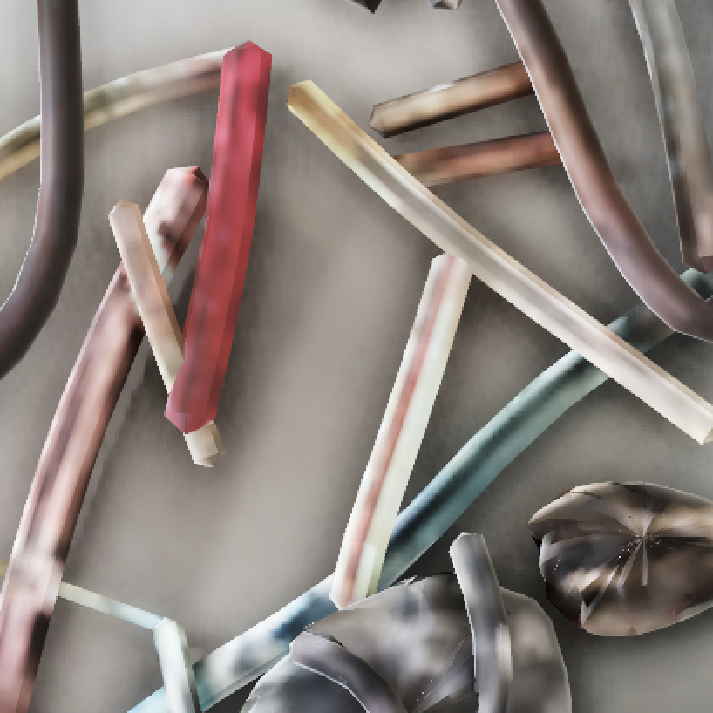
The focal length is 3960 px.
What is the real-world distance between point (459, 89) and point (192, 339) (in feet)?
0.144

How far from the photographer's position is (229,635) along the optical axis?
16.74 inches

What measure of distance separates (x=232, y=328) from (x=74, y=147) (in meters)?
0.026

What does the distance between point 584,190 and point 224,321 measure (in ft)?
0.137

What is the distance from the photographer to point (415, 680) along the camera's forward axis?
15.98 inches

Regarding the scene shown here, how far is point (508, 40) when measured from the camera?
44.8 centimetres

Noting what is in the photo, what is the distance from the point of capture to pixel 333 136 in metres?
0.437

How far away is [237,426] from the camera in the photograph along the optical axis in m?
0.433

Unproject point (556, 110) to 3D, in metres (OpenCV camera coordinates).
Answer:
(0.022, -0.027, 0.430)

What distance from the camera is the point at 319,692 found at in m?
0.408

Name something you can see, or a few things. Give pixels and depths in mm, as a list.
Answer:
- cut snippet [142, 283]: 426 mm

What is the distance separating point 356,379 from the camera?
0.435 m

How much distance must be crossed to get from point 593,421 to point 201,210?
0.049m

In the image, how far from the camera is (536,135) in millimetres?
441

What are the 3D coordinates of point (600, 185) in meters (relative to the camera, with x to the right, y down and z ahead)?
(0.026, -0.018, 0.428)
